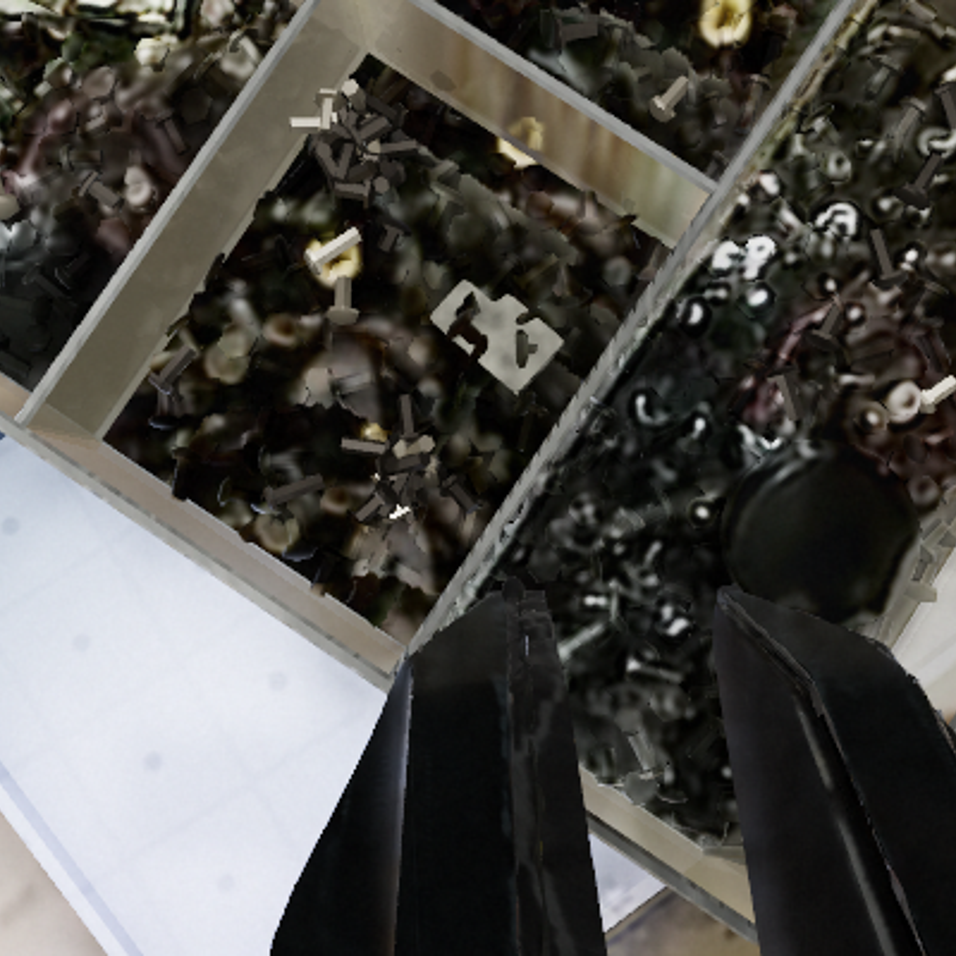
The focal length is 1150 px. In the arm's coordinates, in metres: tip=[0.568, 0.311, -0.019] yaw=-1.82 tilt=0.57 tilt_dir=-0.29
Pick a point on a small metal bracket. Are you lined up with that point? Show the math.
Small metal bracket: at (498, 326)
Spot straight below the gripper: (595, 602)
Gap right in the picture ≈ -0.010 m
Gap up in the picture ≈ 0.031 m
Picture right, in the arm's axes = (cos(yaw), sin(yaw)) = (cos(-1.82), sin(-1.82)) = (-0.247, -0.969)
Picture up, in the arm's axes = (-sin(yaw), cos(yaw)) = (0.969, -0.247)
Move = gap right × picture right + gap up × picture up = -0.010 × (-0.247, -0.969) + 0.031 × (0.969, -0.247) = (0.033, 0.002) m
Target = tip + move = (0.568, 0.311) + (0.033, 0.002) = (0.601, 0.313) m
Distance to move = √(0.033² + 0.002²) = 0.033 m
Lined up (within 0.02 m)? 0.033 ≥ 0.02, so no
